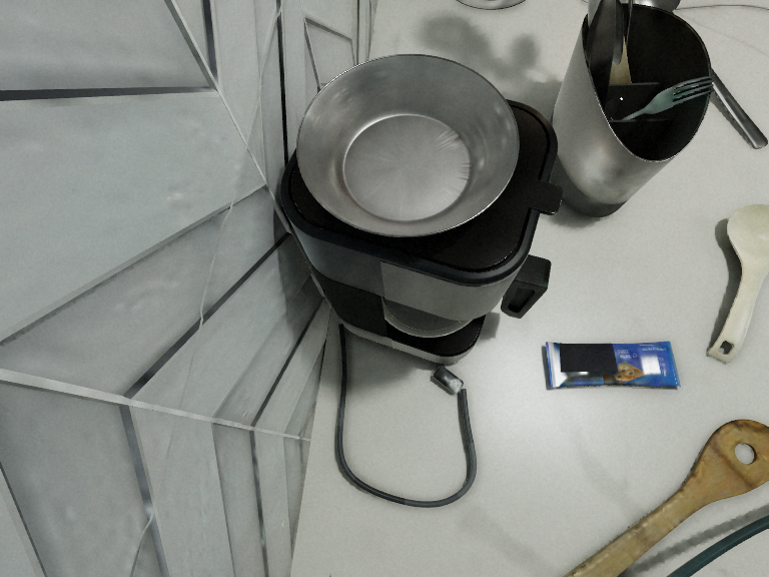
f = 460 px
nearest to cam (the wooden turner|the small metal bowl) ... The small metal bowl
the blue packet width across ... 44 millimetres
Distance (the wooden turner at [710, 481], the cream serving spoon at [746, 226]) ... 299 millimetres
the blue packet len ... 132 millimetres
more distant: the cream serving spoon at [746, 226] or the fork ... The cream serving spoon
